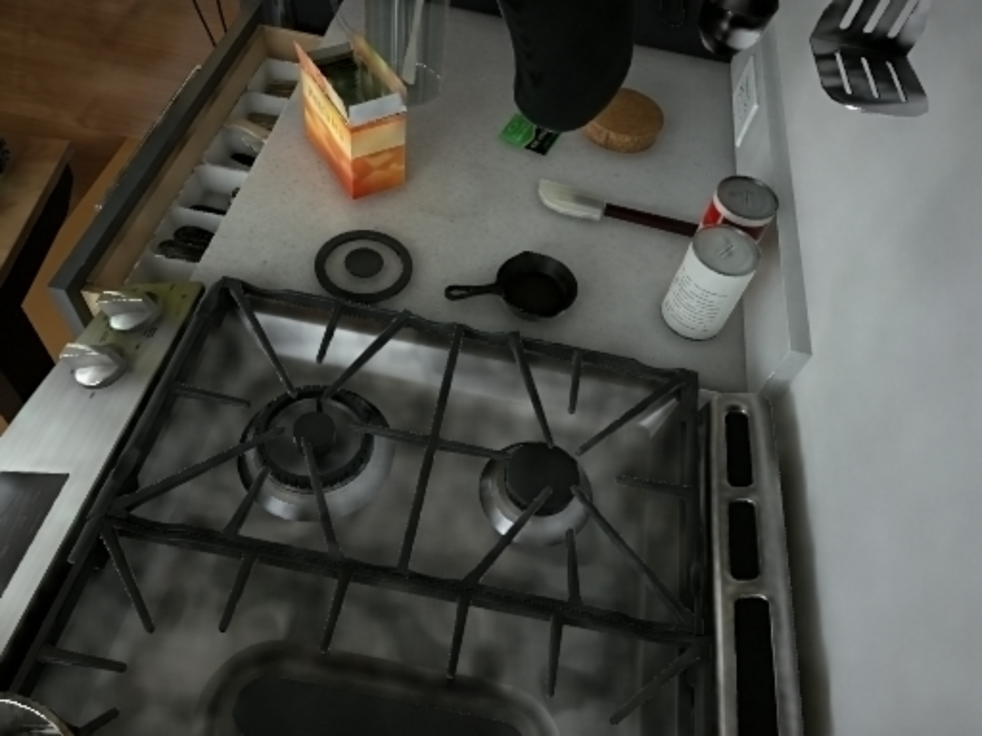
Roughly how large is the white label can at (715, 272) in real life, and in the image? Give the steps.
True size ≈ 13.3 cm
Opposite edges: (683, 337), (738, 228)
Size in pixels = √((738 - 683)² + (337 - 228)²) = 122 px
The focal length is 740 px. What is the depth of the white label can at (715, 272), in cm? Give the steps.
Depth = focal length × true size / size in pixels = 740 × 13.3 / 122 = 80.7 cm
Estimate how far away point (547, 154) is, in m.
1.01
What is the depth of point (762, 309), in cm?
81.8
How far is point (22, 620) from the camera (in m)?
0.56
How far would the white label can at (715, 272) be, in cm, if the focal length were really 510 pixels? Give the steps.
Depth = focal length × true size / size in pixels = 510 × 13.3 / 122 = 55.6 cm
